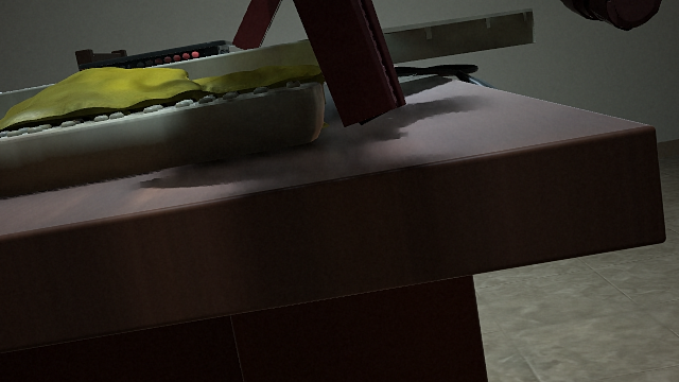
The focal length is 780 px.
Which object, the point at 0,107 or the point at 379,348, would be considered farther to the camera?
the point at 0,107

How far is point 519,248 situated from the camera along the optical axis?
0.227 metres

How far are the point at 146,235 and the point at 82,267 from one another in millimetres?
21

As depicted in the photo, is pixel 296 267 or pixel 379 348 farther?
pixel 379 348

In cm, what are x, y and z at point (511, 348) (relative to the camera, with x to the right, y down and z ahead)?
(44.8, 41.0, 202.8)

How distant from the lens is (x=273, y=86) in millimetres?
347

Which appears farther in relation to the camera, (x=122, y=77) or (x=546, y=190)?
(x=122, y=77)

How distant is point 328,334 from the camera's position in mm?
283

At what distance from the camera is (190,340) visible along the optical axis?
304 mm

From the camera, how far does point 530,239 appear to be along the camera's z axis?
0.226 m

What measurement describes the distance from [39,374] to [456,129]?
7.36 inches

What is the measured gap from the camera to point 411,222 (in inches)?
8.86

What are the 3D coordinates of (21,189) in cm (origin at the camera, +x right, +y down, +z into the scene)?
(-12.7, -0.1, 31.3)

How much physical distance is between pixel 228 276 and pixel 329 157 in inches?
2.49

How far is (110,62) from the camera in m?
0.994

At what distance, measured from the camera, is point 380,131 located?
1.063 ft

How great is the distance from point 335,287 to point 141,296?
0.057m
